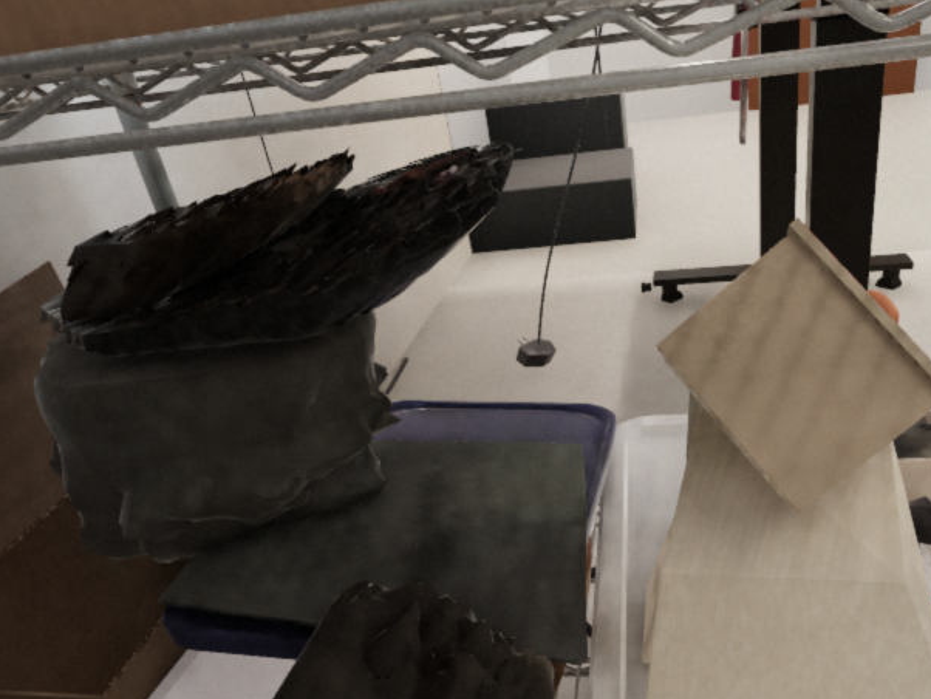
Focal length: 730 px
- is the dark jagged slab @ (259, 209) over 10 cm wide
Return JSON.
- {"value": false}
